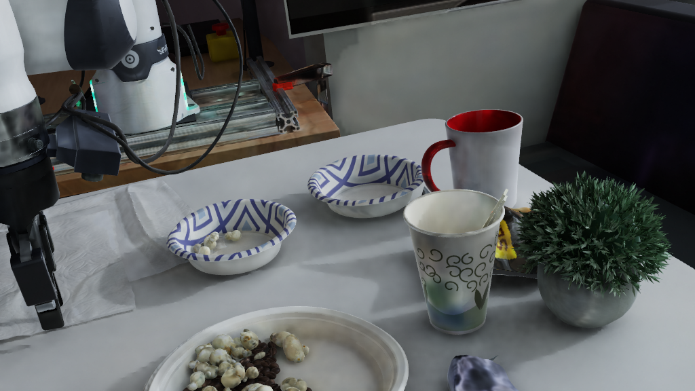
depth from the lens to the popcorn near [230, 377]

26.4 inches

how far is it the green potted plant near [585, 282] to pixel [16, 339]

21.9 inches

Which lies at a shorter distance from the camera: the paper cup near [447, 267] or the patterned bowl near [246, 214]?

The paper cup

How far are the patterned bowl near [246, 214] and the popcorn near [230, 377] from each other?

12.4 inches

